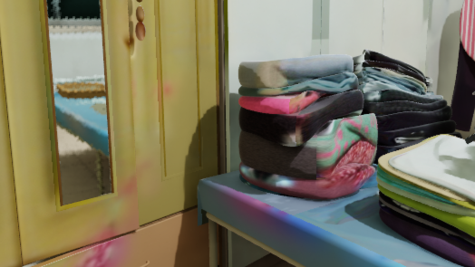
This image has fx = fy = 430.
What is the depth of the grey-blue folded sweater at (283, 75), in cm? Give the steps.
True size ≈ 32.7 cm
Opposite edges: (238, 77), (354, 73)
Size in the image = √((354 - 238)² + (77 - 73)²) = 116 px
Distance = focal length × true size / size in the image = 430 × 32.7 / 116 = 121.2 cm
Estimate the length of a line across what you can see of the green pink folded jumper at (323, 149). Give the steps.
True size ≈ 37.4 cm
Opposite edges: (241, 160), (376, 142)
Size in the image = √((376 - 241)² + (160 - 142)²) = 136 px
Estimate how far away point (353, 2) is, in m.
1.715
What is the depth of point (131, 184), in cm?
111.9
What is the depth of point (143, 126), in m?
1.139
